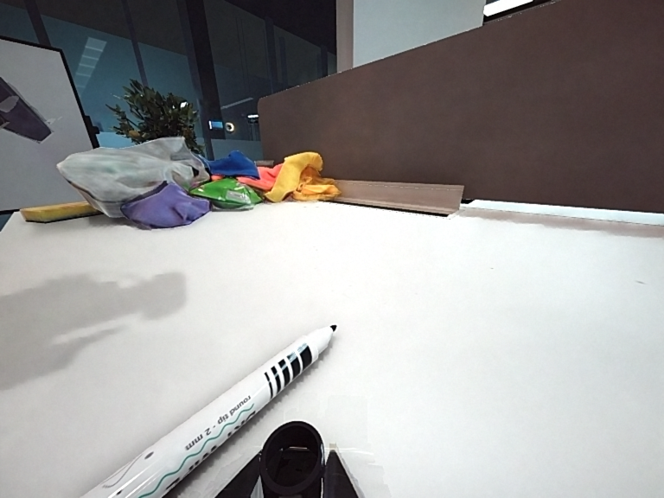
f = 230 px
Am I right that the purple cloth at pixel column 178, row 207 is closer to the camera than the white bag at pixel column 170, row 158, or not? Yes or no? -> yes
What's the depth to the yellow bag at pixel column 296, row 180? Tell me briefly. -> Close to 26.4 inches.
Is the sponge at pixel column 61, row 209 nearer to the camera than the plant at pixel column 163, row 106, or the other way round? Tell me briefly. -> Going with the sponge.
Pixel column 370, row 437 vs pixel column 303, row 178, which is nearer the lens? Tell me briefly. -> Looks like pixel column 370, row 437.
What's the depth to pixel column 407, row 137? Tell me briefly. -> Looks like 22.6 inches.
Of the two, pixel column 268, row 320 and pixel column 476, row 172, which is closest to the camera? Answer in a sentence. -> Pixel column 268, row 320 is closest.
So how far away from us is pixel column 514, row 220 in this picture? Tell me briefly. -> Roughly 16.2 inches.
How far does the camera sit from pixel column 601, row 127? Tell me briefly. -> Estimated at 14.8 inches.
